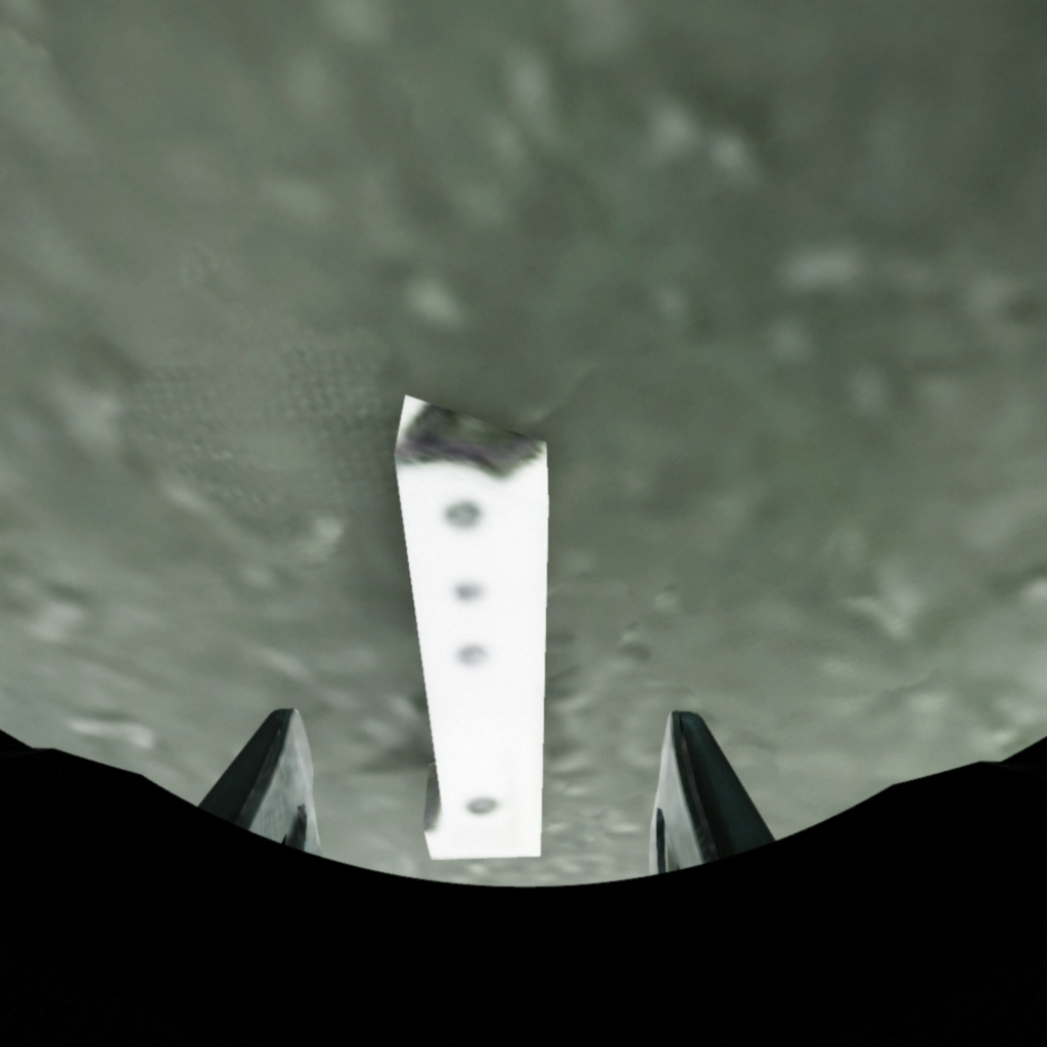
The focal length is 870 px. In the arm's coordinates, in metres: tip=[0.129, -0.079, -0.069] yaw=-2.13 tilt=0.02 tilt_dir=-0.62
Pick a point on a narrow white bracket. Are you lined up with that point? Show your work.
Narrow white bracket: at (468, 645)
Going straight down, the gripper lands at: (481, 703)
Error right in the image ~ -0.002 m
Error up in the image ~ 0.012 m
Image right, in the arm's axes = (cos(yaw), sin(yaw)) = (cos(-2.13), sin(-2.13)) = (-0.531, -0.848)
Image up, in the arm's axes = (-sin(yaw), cos(yaw)) = (0.848, -0.531)
Move = error right * image right + error up * image up = -0.002 * (-0.531, -0.848) + 0.012 * (0.848, -0.531) = (0.011, -0.005) m
New position = tip + move = (0.129, -0.079) + (0.011, -0.005) = (0.140, -0.084) m
Distance to move = sqrt(0.011**2 + (-0.005)**2) = 0.012 m
Lined up (within 0.02 m)? 0.012 < 0.02, so yes
